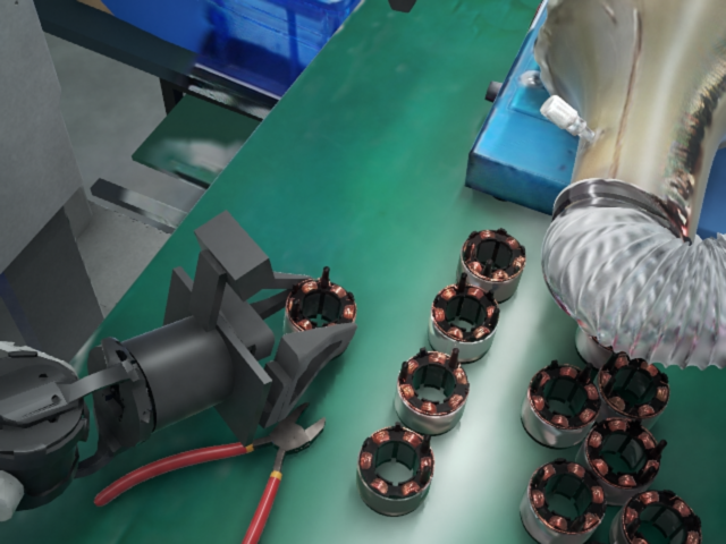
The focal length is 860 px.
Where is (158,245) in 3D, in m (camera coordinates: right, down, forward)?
(-0.312, -0.041, 1.313)

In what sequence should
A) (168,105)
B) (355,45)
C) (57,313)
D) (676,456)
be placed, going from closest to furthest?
1. (676,456)
2. (355,45)
3. (57,313)
4. (168,105)

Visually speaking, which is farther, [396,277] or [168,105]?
[168,105]

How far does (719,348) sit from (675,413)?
179 mm

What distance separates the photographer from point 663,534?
21.98 inches

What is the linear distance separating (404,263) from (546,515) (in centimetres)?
23.1

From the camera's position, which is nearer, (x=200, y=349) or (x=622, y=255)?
(x=622, y=255)

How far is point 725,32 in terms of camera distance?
0.55 metres

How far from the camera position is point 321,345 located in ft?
1.77

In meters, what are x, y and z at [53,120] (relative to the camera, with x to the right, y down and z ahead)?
(-0.315, -0.154, 0.878)

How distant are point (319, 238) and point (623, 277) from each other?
0.957 ft

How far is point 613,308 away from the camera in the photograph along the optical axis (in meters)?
0.46

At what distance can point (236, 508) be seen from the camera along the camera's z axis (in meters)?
0.56

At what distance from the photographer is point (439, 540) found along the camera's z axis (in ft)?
1.81

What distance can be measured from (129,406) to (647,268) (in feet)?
0.96

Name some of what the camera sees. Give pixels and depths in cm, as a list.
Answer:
- red handled wire cutters (290, 435): 58.0 cm
- copper wound stator (311, 292): 60.0 cm

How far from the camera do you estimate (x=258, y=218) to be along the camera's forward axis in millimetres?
702

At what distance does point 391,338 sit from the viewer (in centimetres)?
64.0
